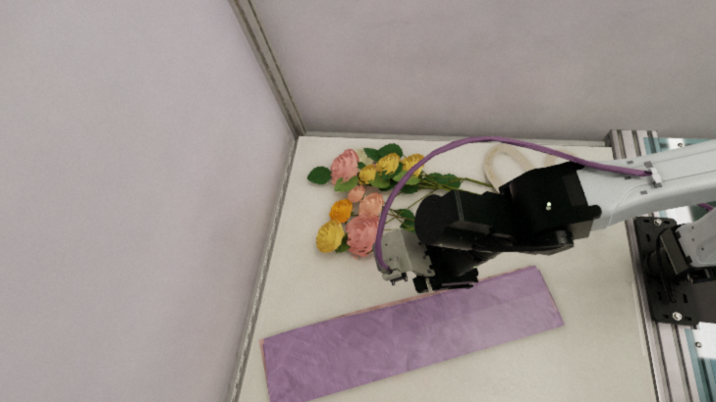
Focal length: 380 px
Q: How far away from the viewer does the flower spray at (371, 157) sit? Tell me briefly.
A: It's about 83.8 cm away.
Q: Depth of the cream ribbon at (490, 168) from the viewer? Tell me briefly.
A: Estimated at 82.6 cm.
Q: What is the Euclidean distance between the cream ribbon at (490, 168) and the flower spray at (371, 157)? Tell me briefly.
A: Just about 26.2 cm.
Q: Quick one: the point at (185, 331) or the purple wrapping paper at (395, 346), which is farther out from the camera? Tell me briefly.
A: It would be the purple wrapping paper at (395, 346).
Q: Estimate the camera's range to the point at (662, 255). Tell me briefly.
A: 65.2 cm or so.
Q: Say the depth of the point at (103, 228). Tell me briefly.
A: 41.4 cm from the camera.
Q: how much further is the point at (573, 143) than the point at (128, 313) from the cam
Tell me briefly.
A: Close to 41.3 cm.
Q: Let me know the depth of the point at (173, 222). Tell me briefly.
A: Its depth is about 53.0 cm.
